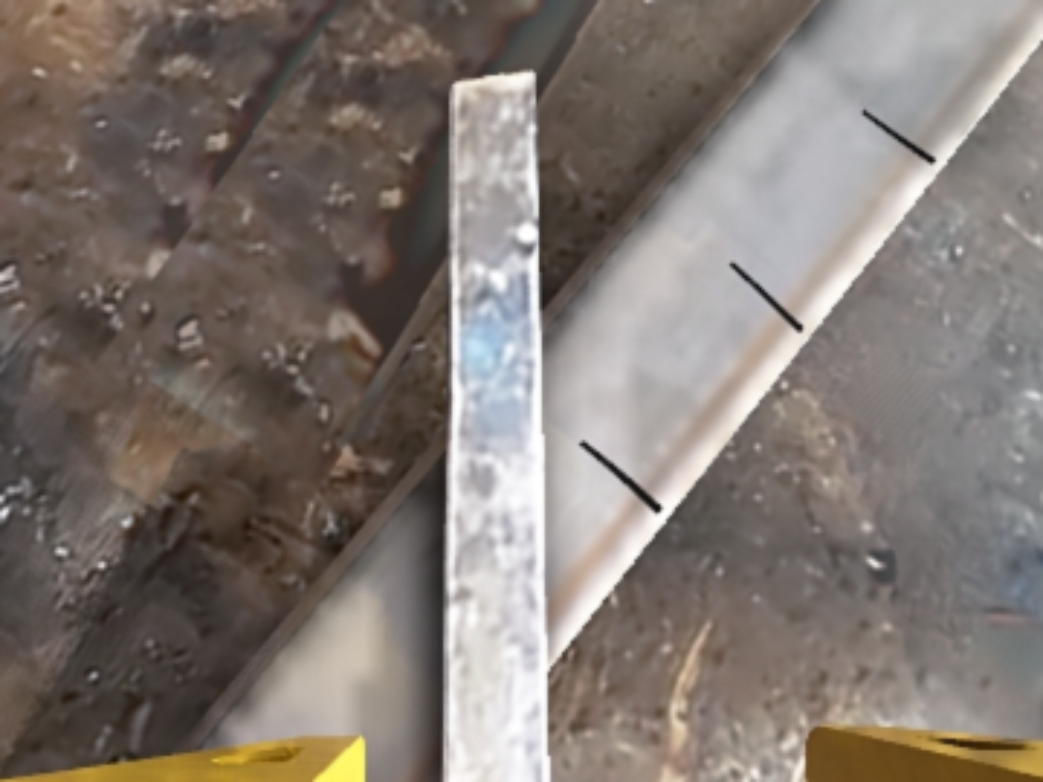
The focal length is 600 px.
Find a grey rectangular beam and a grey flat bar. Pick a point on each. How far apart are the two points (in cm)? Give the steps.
Grey rectangular beam: at (772, 172), depth: about 14.0 cm
Grey flat bar: at (508, 551), depth: about 12.3 cm
Difference across the image: about 10.3 cm
Depth difference = 14.0 - 12.3 = 1.7 cm
Straight-line distance = sqrt(difference across the image^2 + depth difference^2) = sqrt(10.3^2 + 1.7^2) = 10.4 cm
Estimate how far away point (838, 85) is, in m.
0.143
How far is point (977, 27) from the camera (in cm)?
14.4
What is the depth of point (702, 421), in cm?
13.4
